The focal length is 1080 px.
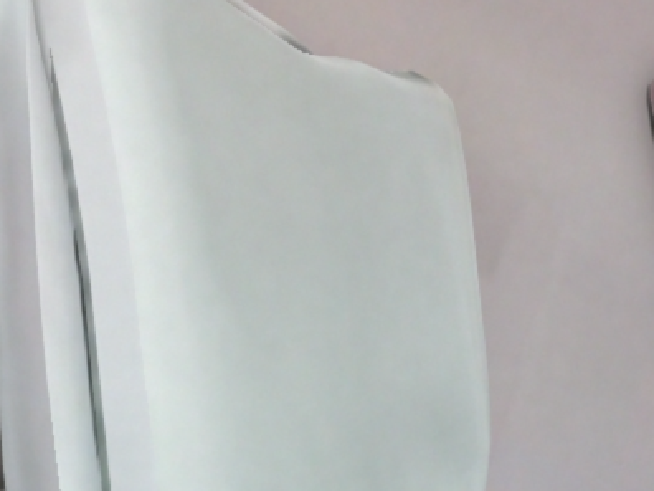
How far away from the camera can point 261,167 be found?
0.102m

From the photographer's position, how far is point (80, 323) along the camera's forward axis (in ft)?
0.294

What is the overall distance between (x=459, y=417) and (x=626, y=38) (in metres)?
0.178

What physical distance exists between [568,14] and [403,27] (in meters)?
0.046

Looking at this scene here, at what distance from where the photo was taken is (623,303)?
290mm

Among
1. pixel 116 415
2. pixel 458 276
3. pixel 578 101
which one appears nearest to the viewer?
pixel 116 415

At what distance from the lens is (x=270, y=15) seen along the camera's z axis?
0.914ft

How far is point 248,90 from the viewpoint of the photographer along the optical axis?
104mm

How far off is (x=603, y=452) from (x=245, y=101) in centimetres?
21.4

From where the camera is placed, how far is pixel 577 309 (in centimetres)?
28.8

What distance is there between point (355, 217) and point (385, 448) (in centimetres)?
2.6

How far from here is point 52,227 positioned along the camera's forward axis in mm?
91

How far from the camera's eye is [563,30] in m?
0.290

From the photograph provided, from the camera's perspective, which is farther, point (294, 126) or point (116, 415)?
point (294, 126)

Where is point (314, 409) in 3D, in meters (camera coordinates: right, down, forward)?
(-0.001, 0.014, 0.095)

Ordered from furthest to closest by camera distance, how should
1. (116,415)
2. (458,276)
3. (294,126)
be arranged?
(458,276) > (294,126) > (116,415)

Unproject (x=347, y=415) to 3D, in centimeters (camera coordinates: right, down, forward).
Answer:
(0.2, 1.6, 10.0)

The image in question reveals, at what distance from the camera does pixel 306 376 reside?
0.316ft

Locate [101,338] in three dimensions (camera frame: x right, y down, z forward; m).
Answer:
(-0.017, 0.007, 0.085)

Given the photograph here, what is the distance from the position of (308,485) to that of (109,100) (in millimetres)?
35

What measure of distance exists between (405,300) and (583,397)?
172 mm

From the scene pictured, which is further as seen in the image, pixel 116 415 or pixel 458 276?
pixel 458 276
